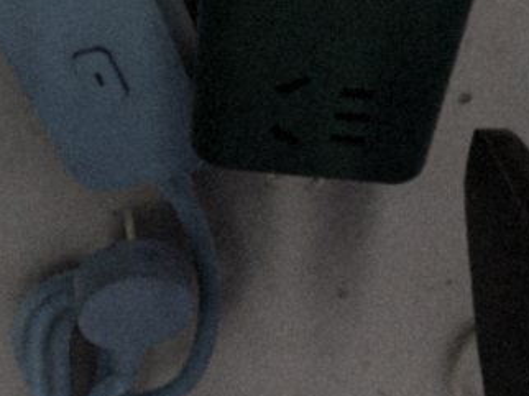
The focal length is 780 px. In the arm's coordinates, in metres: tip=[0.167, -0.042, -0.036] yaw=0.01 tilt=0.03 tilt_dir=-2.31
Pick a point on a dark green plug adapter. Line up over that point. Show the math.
Dark green plug adapter: at (337, 22)
Going straight down, the gripper lands at: (241, 64)
Gap right in the picture ≈ 0.020 m
Gap up in the picture ≈ 0.011 m
Picture right, in the arm's axes = (cos(yaw), sin(yaw)) = (cos(0.01), sin(0.01)) = (1.000, 0.010)
Picture up, in the arm's axes = (-sin(yaw), cos(yaw)) = (-0.010, 1.000)
Move = gap right × picture right + gap up × picture up = 0.020 × (1.000, 0.010) + 0.011 × (-0.010, 1.000) = (0.020, 0.011) m
Target = tip + move = (0.167, -0.042) + (0.020, 0.011) = (0.187, -0.031) m
Distance to move = √(0.020² + 0.011²) = 0.023 m
Lined up before the move (within 0.02 m)? 0.023 ≥ 0.02, so no
